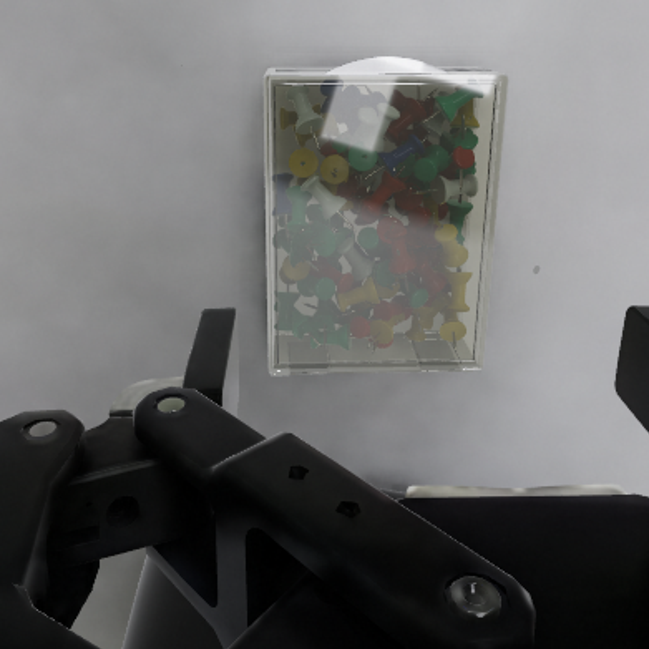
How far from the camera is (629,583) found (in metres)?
0.088

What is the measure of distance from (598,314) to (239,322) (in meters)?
0.124

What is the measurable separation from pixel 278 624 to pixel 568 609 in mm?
32

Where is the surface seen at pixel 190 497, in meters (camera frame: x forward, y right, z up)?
(0.117, -0.021, -0.026)

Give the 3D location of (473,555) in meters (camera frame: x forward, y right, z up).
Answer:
(0.081, 0.016, -0.024)

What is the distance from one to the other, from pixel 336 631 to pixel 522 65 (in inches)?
7.30

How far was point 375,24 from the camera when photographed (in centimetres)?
20.9

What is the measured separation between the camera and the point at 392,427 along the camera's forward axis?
10.60 inches

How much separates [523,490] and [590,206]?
0.159 meters

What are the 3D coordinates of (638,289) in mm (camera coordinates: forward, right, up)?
(252, 107, 13)

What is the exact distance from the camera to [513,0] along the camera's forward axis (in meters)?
0.208

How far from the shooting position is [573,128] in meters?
0.226

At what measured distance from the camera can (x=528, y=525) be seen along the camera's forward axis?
0.097 metres

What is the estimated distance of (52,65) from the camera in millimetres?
208

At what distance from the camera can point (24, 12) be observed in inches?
7.91

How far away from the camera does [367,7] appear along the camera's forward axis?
0.677 feet
